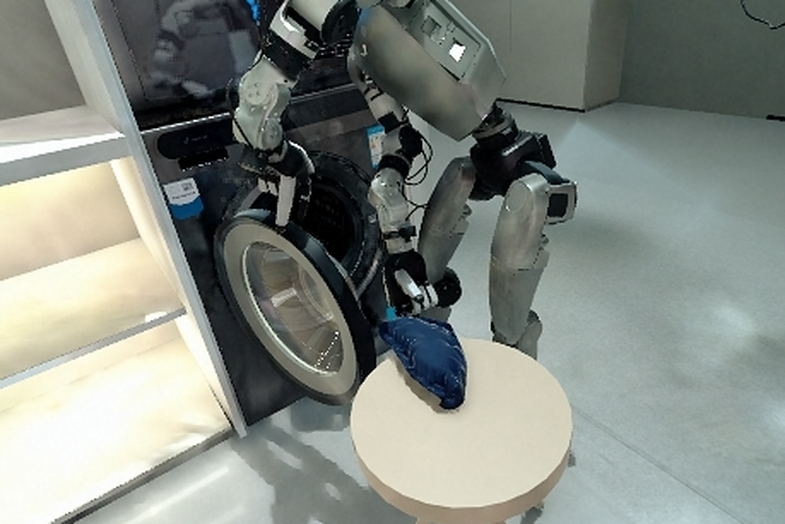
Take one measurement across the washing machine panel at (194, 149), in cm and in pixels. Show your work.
Actual span ~ 10.1 cm
Endpoints: (188, 125), (201, 172)
Span in pixels = sqrt((201 - 188)**2 + (172 - 125)**2) = 49 px
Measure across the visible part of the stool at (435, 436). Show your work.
Actual span ~ 31.6 cm
Endpoints: (352, 436), (571, 436)
Span in pixels = 571 - 352 = 219 px
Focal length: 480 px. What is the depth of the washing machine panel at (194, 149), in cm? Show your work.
Distance from the camera = focal length * actual span / span in pixels = 480 * 10.1 / 49 = 98.9 cm
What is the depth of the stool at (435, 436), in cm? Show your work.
Distance from the camera = focal length * actual span / span in pixels = 480 * 31.6 / 219 = 69.3 cm
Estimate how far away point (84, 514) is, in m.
1.169
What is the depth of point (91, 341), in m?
1.042
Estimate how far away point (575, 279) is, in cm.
186.1
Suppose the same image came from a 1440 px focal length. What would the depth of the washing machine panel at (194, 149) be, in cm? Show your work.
Distance from the camera = focal length * actual span / span in pixels = 1440 * 10.1 / 49 = 296.8 cm
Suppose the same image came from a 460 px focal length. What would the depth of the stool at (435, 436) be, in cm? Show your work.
Distance from the camera = focal length * actual span / span in pixels = 460 * 31.6 / 219 = 66.4 cm
